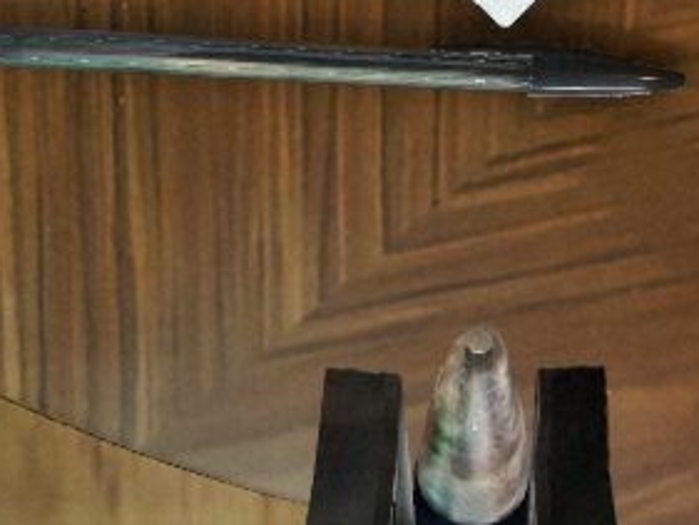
How far does the camera sit from the thin dark pen located at (x=434, y=70)? -> 13.5 inches
Distance of the spot at pixel (x=677, y=329) relative to the thin dark pen located at (x=434, y=70)? -> 3.3 inches
Camera-to-spot at pixel (x=677, y=329) range? -> 14.7 inches
How far away from the viewer does the spot at pixel (x=135, y=130) sit? -> 13.9 inches
From the camera, how far is the spot at pixel (x=481, y=309)? -> 14.6 inches
